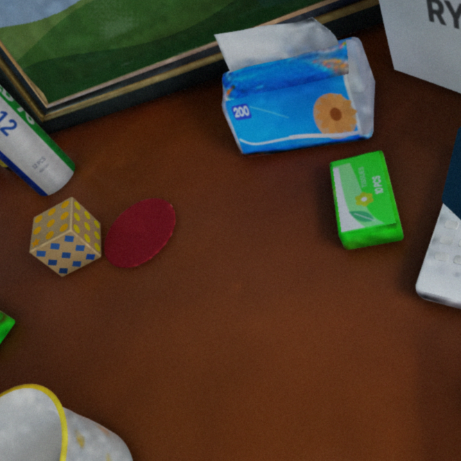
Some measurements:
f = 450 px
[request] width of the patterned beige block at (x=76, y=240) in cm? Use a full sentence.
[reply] The true width of the patterned beige block at (x=76, y=240) is 8.3 centimeters.
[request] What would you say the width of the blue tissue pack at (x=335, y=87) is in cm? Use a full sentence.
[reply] The true width of the blue tissue pack at (x=335, y=87) is 9.1 centimeters.
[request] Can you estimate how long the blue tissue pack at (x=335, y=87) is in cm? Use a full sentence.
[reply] In the real world, the longest dimension of the blue tissue pack at (x=335, y=87) is about 14.9 centimeters.
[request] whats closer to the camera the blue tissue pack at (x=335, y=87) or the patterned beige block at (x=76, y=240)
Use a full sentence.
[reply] Comparing how far the blue tissue pack at (x=335, y=87) and the patterned beige block at (x=76, y=240) are from the camera, the nearer is the blue tissue pack.
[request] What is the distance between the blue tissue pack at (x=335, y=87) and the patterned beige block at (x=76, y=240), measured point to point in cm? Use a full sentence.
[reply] The blue tissue pack at (x=335, y=87) and the patterned beige block at (x=76, y=240) sit about 29.9 centimeters from each other.
